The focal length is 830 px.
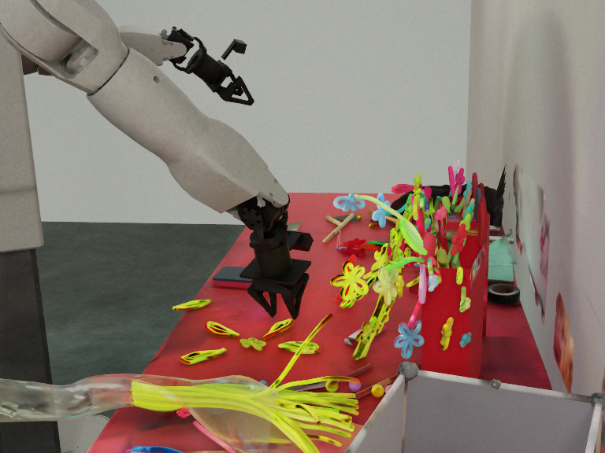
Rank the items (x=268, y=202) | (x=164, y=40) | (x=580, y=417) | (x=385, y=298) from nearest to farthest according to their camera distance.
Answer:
(x=580, y=417) < (x=385, y=298) < (x=268, y=202) < (x=164, y=40)

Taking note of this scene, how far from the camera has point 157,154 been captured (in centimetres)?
122.1

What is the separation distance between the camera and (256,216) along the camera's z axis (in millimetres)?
1287

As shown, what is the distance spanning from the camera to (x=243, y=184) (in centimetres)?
123.8

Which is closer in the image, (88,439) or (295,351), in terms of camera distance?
(295,351)

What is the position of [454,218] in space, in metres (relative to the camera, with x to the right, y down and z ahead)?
(0.237, -0.013, 1.290)

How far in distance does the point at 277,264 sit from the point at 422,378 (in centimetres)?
53.8

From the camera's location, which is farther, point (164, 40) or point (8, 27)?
point (164, 40)

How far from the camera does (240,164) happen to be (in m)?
1.245

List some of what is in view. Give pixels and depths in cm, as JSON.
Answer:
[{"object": "black tape roll", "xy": [512, 293], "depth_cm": 149.6}, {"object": "clear plastic sleeve", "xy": [250, 403], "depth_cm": 104.3}]

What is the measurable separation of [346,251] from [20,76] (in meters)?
0.740

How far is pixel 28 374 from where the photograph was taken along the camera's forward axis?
1.689 meters

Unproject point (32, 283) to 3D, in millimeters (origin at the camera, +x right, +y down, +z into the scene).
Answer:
(-534, 113, 1641)

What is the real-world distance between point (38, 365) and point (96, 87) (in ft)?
2.511

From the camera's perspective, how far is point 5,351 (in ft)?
5.447

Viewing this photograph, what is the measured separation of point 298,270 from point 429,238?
1.124 ft

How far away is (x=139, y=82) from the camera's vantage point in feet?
3.765

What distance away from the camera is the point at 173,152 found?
1.207 meters
